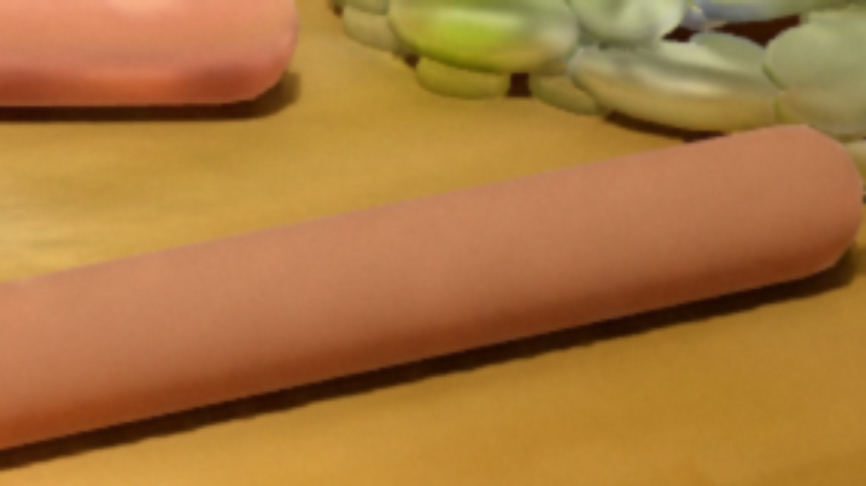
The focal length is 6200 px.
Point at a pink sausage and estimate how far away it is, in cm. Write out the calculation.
Pixel: (560, 259)
Opposite edges: (351, 213), (383, 367)
Apparent size = sqrt((383 - 351)**2 + (367 - 213)**2) = 157 px
Actual size ~ 1.8 cm
Distance = focal length * actual size / apparent size = 6200 * 1.8 / 157 = 71.1 cm
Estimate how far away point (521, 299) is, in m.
0.721
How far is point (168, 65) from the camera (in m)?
0.762
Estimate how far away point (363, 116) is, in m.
0.773
